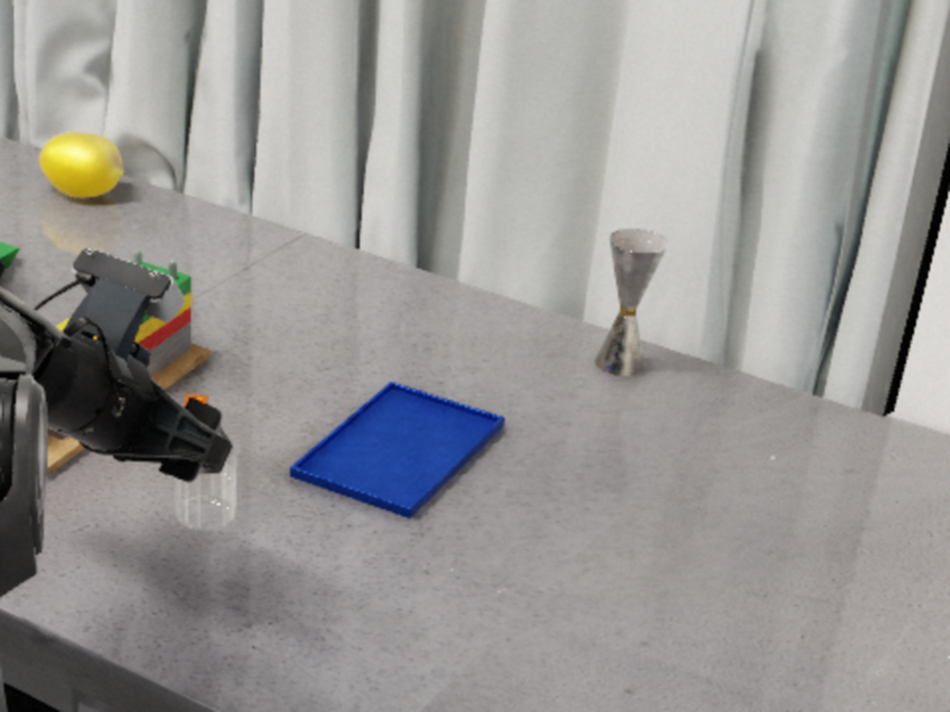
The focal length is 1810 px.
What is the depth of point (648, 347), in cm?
154.9
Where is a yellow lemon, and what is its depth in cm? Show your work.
Pixel: (72, 162)
Edge pixels: (39, 164), (121, 164)
Span in the image = 121 - 39 = 82 px
Real span ≈ 8.1 cm
Distance = focal length · real span / span in the image = 1810 · 8.1 / 82 = 178.8 cm
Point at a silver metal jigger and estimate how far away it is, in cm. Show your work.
Pixel: (634, 251)
Edge pixels: (621, 375), (640, 228)
Span in the image = √((640 - 621)² + (375 - 228)²) = 148 px
Real span ≈ 12.1 cm
Distance = focal length · real span / span in the image = 1810 · 12.1 / 148 = 148.0 cm
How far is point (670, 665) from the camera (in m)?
1.175
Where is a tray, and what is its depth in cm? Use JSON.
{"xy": [386, 468], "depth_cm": 136.5}
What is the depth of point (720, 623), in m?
1.215
